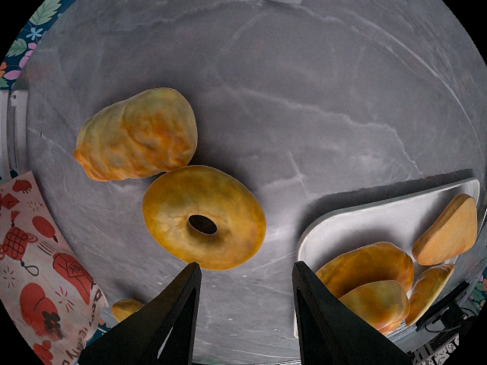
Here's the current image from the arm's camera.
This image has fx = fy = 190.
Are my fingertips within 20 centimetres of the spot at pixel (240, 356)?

No

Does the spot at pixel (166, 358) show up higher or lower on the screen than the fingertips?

Lower

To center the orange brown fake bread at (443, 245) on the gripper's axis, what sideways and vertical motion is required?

23.0 centimetres right and 3.3 centimetres down

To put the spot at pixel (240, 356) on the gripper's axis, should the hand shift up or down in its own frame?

Down

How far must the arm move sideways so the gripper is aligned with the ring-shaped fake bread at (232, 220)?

1.1 centimetres left

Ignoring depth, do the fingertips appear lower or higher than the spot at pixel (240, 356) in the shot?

Higher

